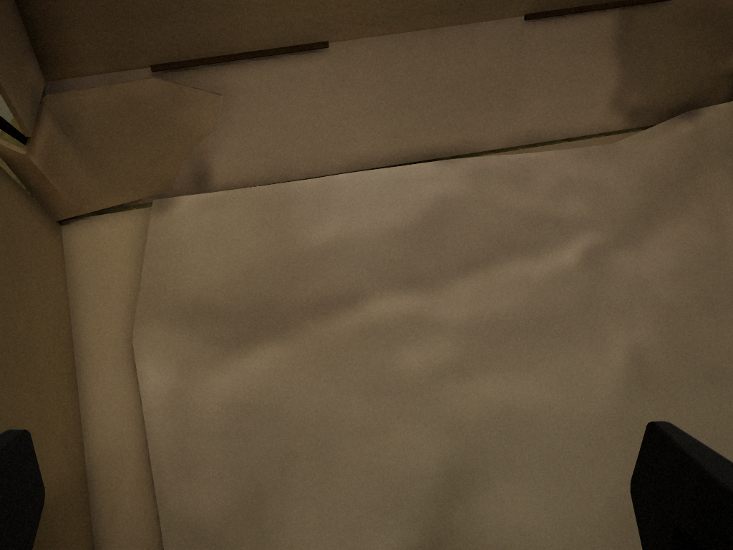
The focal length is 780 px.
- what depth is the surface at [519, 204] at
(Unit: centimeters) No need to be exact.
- It's 25cm away.
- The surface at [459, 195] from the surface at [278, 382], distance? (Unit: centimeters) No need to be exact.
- Roughly 8cm in a straight line.
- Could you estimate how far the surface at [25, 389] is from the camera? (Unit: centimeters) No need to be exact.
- That's 19cm.
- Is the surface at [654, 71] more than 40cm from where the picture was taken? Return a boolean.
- false
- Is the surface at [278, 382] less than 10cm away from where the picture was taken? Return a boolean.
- false
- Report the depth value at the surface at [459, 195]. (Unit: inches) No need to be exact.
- Maybe 10in.
